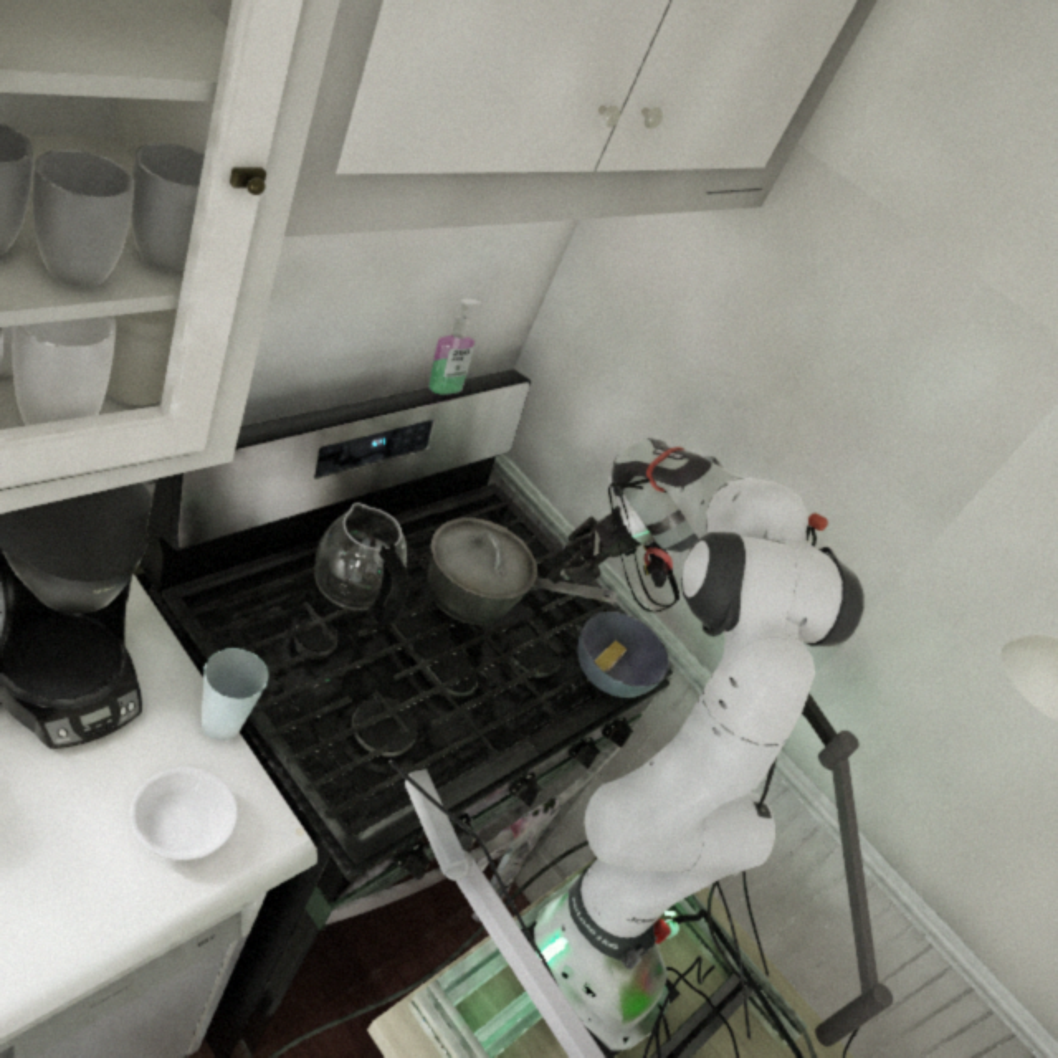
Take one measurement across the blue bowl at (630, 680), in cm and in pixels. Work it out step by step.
Actual span ≈ 17.3 cm
Edge pixels: (586, 620), (653, 687)
Span in pixels = √((653 - 586)² + (687 - 620)²) = 95 px
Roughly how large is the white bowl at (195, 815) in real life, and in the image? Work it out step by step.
Actual span ≈ 13.6 cm
Edge pixels: (131, 813), (237, 813)
Span in pixels = 237 - 131 = 106 px
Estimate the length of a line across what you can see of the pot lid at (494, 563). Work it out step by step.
Actual span ≈ 19.5 cm
Edge pixels: (434, 533), (533, 583)
Span in pixels = √((533 - 434)² + (583 - 533)²) = 111 px
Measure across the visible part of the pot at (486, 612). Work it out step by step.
Actual span ≈ 15.2 cm
Edge pixels: (427, 578), (507, 612)
Span in pixels = √((507 - 427)² + (612 - 578)²) = 87 px
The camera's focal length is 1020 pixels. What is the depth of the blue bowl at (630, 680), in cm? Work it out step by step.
Depth = focal length · actual span / span in pixels = 1020 · 17.3 / 95 = 185.7 cm
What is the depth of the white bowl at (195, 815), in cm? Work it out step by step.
Depth = focal length · actual span / span in pixels = 1020 · 13.6 / 106 = 130.9 cm
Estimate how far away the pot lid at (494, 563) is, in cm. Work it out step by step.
Depth = focal length · actual span / span in pixels = 1020 · 19.5 / 111 = 179.2 cm
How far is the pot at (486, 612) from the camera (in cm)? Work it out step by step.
Depth = focal length · actual span / span in pixels = 1020 · 15.2 / 87 = 178.2 cm
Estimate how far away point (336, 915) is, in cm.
152.7
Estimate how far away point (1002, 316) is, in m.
1.421
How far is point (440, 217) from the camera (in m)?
1.176
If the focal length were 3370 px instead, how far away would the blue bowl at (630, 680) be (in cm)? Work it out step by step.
Depth = focal length · actual span / span in pixels = 3370 · 17.3 / 95 = 613.7 cm
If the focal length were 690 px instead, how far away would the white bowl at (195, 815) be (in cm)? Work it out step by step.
Depth = focal length · actual span / span in pixels = 690 · 13.6 / 106 = 88.5 cm
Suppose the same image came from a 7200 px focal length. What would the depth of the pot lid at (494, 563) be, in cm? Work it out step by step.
Depth = focal length · actual span / span in pixels = 7200 · 19.5 / 111 = 1264.9 cm
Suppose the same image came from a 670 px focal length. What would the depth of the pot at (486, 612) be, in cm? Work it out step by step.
Depth = focal length · actual span / span in pixels = 670 · 15.2 / 87 = 117.1 cm
